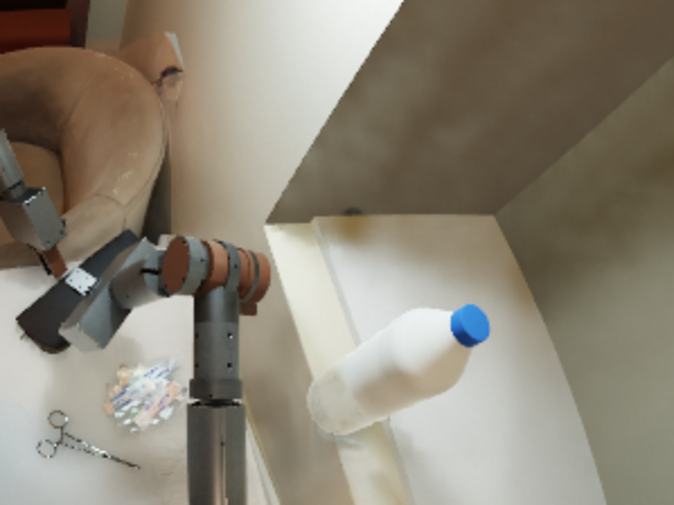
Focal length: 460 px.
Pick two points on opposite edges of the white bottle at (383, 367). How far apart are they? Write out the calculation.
Physical span ≈ 7.0 cm
Edges: (368, 340), (406, 407)
Span in the image = √((406 − 368)² + (407 − 340)²) = 77 px
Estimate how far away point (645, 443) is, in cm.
55.8
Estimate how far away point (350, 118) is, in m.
0.451
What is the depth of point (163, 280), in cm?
43.5
